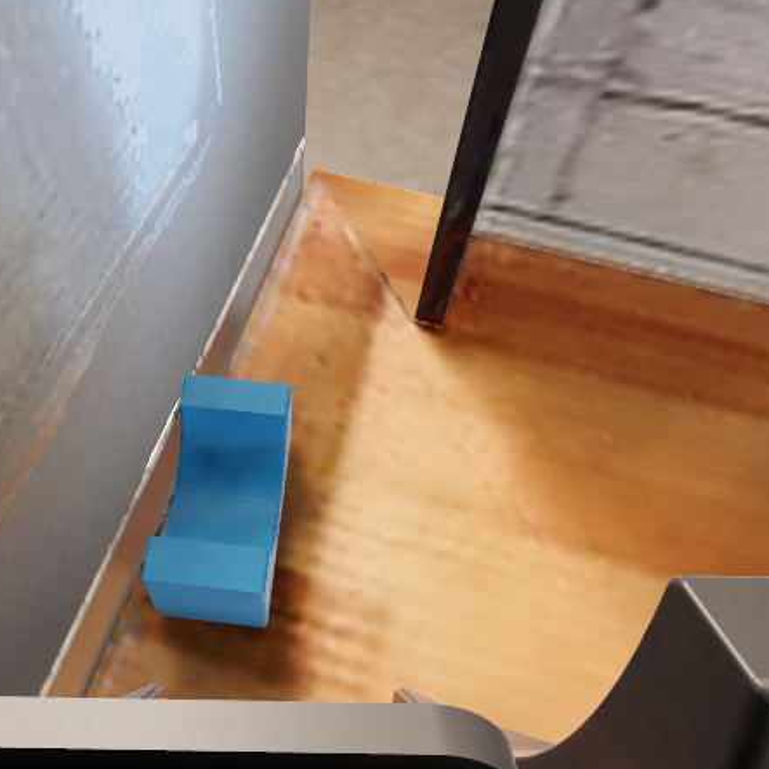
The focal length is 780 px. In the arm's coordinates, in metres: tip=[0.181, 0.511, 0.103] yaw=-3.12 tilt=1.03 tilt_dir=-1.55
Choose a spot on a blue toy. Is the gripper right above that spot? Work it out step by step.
Blue toy: pixel (230, 559)
Where the gripper would land: (279, 731)
Gap right in the image ≈ -0.013 m
Gap up in the image ≈ 0.035 m
Image right, in the arm's axes = (cos(yaw), sin(yaw)) = (cos(-3.12), sin(-3.12)) = (-1.000, -0.022)
Image up, in the arm's axes = (-sin(yaw), cos(yaw)) = (0.022, -1.000)
Move = gap right × image right + gap up × image up = -0.013 × (-1.000, -0.022) + 0.035 × (0.022, -1.000) = (0.014, -0.035) m
New position = tip + move = (0.181, 0.511) + (0.014, -0.035) = (0.195, 0.476) m
Length of the move = √(0.014² + (-0.035)²) = 0.038 m
Lined up (within 0.02 m)? 0.038 ≥ 0.02, so no
